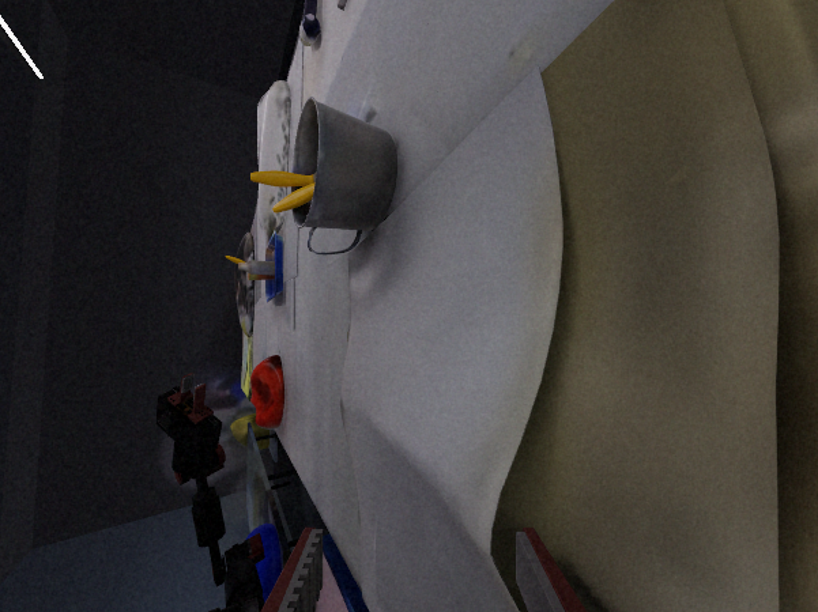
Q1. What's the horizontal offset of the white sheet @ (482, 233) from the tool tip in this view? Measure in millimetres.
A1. Around 50 millimetres right.

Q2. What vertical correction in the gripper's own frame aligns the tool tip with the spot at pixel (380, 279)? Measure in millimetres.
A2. Shift 117 millimetres up.

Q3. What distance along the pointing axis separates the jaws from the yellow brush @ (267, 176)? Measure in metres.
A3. 0.275 metres along the approach axis.

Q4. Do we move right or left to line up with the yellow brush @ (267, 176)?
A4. I'd say left.

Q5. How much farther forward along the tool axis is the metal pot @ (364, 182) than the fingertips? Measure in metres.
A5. Around 0.215 metres to go.

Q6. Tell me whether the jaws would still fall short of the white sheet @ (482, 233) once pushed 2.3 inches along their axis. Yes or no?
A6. Yes.

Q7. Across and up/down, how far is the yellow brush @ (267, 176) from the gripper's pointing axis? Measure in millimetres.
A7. Shift 181 millimetres left and 249 millimetres up.

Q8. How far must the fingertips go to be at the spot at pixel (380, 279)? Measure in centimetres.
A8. The spot at pixel (380, 279) is 29.1 centimetres away.

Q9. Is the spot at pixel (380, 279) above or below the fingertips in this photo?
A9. In the photo, the spot at pixel (380, 279) is above the fingertips.

